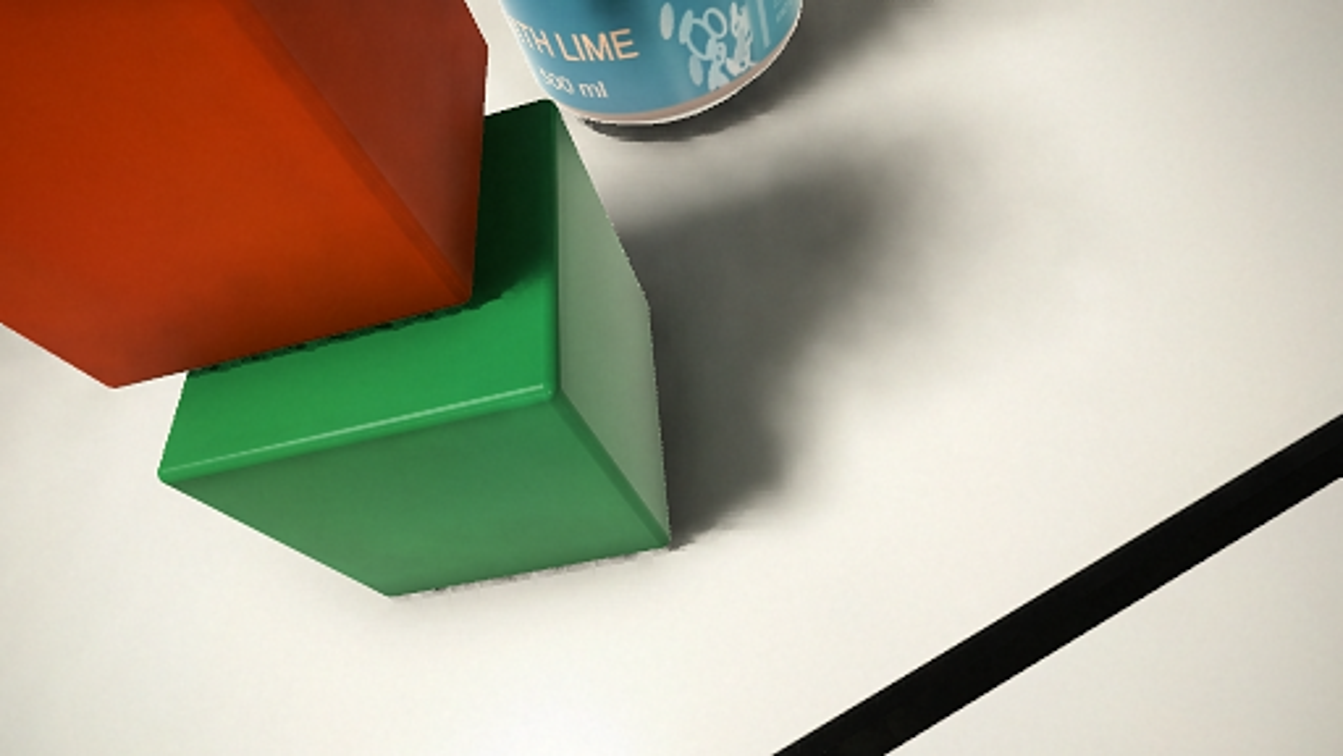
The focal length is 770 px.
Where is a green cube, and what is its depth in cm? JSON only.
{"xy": [402, 452], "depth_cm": 8.8}
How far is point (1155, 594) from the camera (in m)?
0.101
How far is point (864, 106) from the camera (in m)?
0.162
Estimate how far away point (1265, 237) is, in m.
0.124
